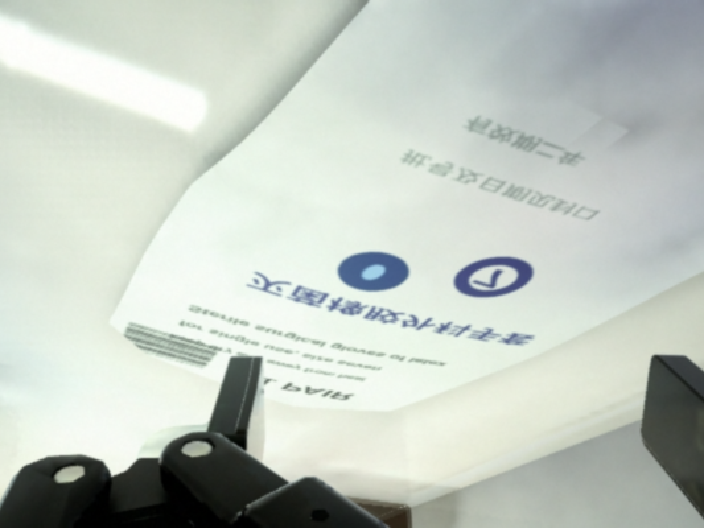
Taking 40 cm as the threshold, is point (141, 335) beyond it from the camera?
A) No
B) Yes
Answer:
A
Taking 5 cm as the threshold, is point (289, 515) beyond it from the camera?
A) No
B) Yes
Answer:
B
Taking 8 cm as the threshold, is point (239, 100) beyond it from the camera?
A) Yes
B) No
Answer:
A
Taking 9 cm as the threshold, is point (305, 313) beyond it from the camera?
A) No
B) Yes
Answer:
B
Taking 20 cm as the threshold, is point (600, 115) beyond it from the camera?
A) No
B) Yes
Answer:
A
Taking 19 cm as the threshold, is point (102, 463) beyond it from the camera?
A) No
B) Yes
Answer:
A
